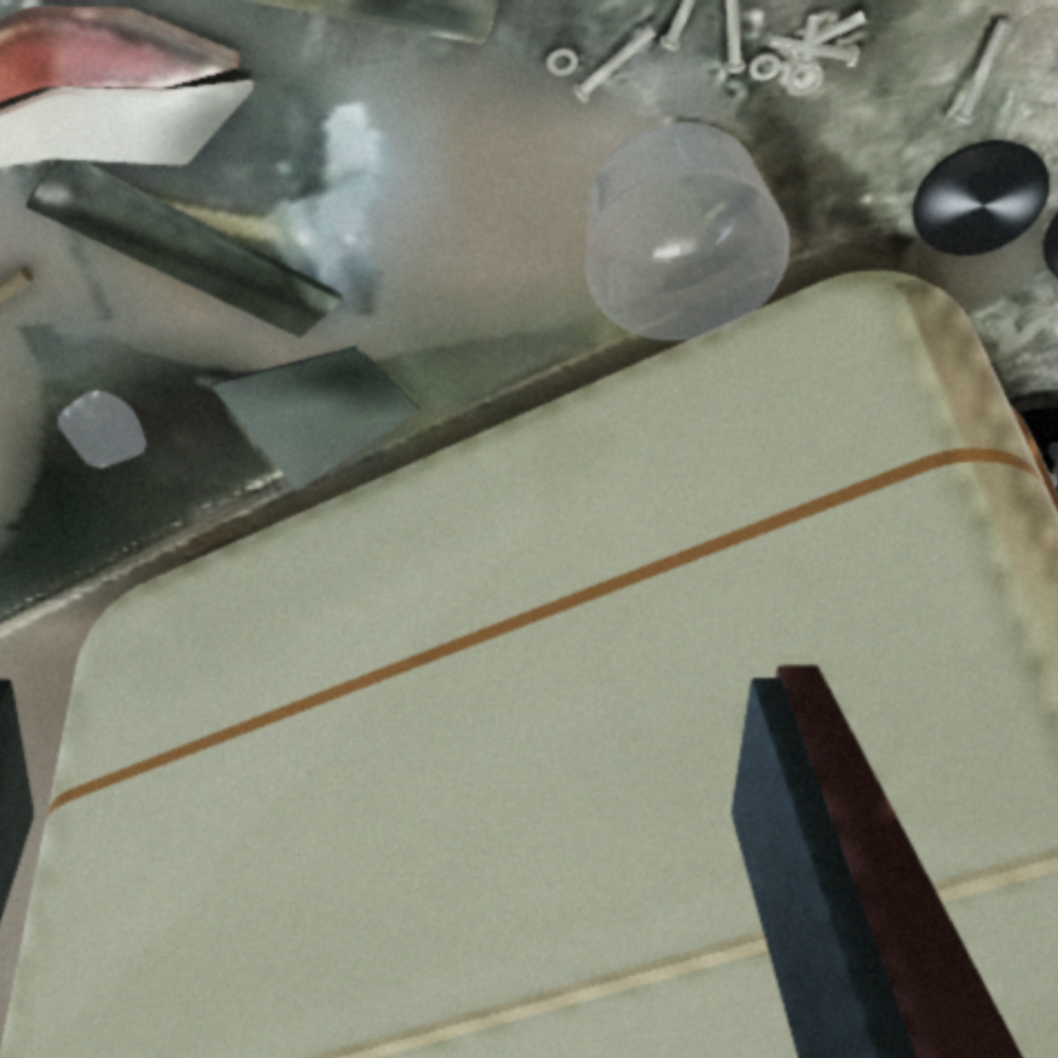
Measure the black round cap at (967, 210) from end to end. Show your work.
Real size: about 4.6 cm
Endpoints: (931, 247), (1030, 149)
Size in pixels = sqrt((1030 - 931)^2 + (247 - 149)^2) = 139 px
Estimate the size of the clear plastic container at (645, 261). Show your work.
Real size: about 7.4 cm
Endpoints: (686, 122), (686, 340)
Size in pixels = 340 - 122 = 218 px
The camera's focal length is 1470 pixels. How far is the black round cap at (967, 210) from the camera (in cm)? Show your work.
Depth = focal length * real size / size in pixels = 1470 * 4.6 / 139 = 48.6 cm
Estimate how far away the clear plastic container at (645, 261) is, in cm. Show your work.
Depth = focal length * real size / size in pixels = 1470 * 7.4 / 218 = 49.9 cm
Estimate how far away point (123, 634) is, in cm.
62.2
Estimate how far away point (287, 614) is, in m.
0.571
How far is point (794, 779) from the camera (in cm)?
14.1
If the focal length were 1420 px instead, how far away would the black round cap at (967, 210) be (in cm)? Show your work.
Depth = focal length * real size / size in pixels = 1420 * 4.6 / 139 = 47.0 cm
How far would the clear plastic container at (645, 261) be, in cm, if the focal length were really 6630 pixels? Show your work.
Depth = focal length * real size / size in pixels = 6630 * 7.4 / 218 = 225.1 cm
